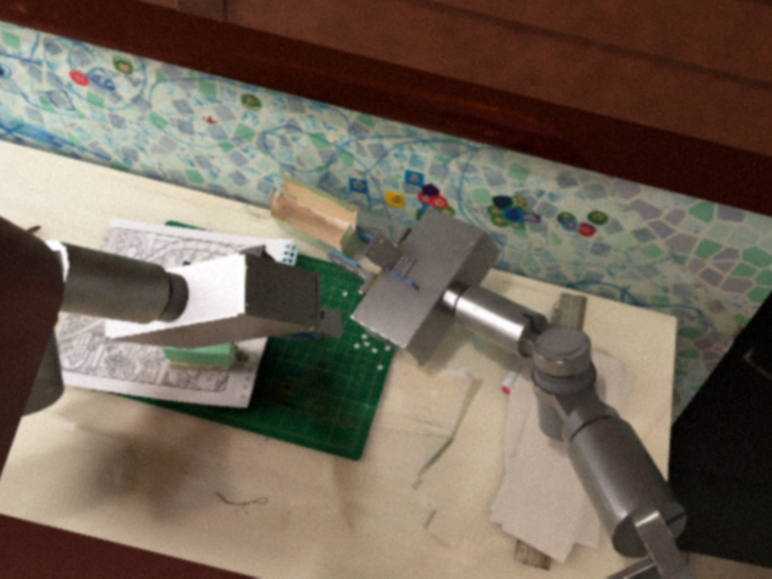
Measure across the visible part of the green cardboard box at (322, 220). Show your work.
Actual size ≈ 11.1 cm
Endpoints: (270, 194), (359, 239)
Apparent size = sqrt((359 - 270)^2 + (239 - 194)^2) = 100 px
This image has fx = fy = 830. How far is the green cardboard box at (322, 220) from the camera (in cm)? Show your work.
Distance = focal length * actual size / apparent size = 830 * 11.1 / 100 = 92.1 cm
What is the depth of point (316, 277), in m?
0.638
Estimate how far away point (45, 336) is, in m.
0.162
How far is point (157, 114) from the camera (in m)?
0.934
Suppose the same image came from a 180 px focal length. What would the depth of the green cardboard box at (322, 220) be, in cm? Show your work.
Distance = focal length * actual size / apparent size = 180 * 11.1 / 100 = 20.0 cm
